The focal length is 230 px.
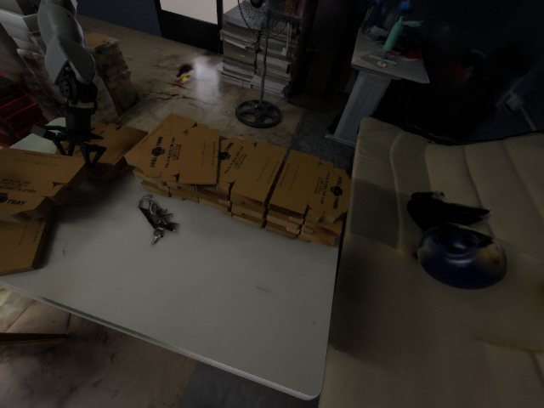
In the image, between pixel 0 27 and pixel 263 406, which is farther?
pixel 0 27

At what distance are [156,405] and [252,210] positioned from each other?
1.042 meters

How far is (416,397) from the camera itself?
80.1 cm

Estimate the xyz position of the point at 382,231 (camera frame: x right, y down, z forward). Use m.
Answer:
(0.589, 0.148, 1.216)

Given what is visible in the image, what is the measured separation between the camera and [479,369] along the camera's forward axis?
0.857 meters

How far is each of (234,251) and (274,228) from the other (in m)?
0.145

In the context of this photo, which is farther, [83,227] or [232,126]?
[232,126]

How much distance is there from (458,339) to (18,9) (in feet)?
8.894

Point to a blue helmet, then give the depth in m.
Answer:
(476,252), 0.888 m

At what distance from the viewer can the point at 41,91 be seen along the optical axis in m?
1.680

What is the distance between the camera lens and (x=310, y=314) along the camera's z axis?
62.3cm

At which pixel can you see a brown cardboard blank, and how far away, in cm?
(161,150), 70.3 cm

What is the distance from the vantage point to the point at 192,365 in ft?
3.665

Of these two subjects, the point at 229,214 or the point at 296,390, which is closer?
the point at 296,390

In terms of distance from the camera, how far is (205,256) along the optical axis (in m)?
0.682

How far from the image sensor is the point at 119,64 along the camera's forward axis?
1961mm

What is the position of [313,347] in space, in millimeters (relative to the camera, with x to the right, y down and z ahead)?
(105, 364, 578)

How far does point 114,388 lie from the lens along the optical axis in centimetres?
103.0

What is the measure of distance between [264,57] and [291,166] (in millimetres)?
1760
